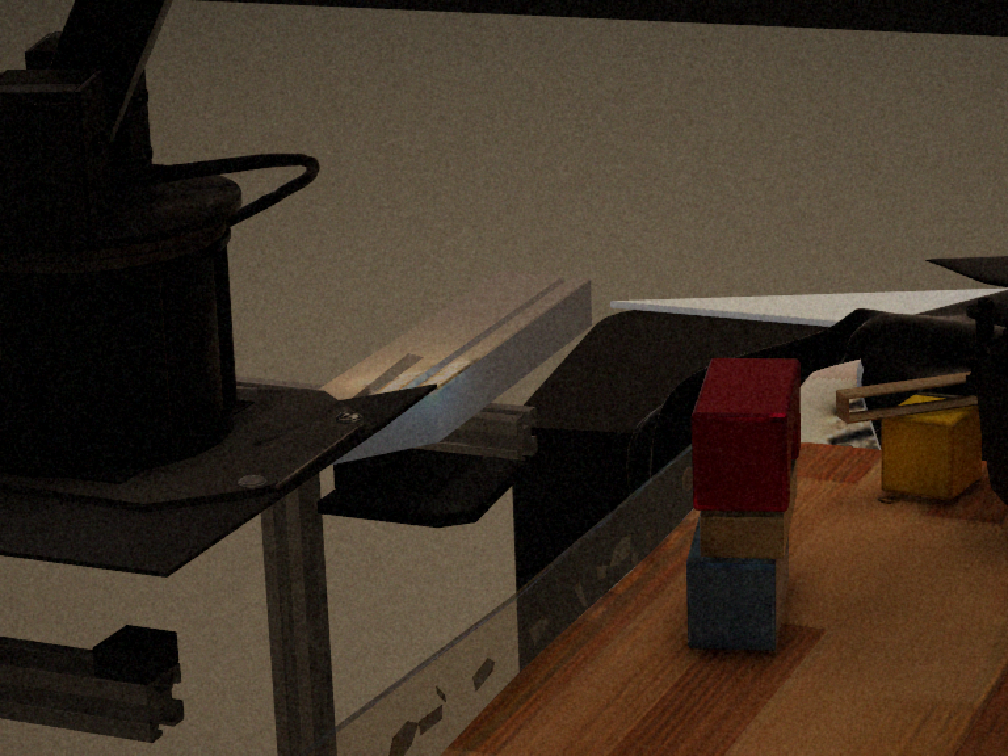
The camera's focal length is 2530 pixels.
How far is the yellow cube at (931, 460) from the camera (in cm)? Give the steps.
Real size ≈ 3.1 cm
Endpoints: (931, 412), (931, 498)
Apparent size = 498 - 412 = 86 px
Depth = focal length * real size / apparent size = 2530 * 3.1 / 86 = 91.2 cm
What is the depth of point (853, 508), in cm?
89.5
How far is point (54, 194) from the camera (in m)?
0.764
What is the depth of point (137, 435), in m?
0.808
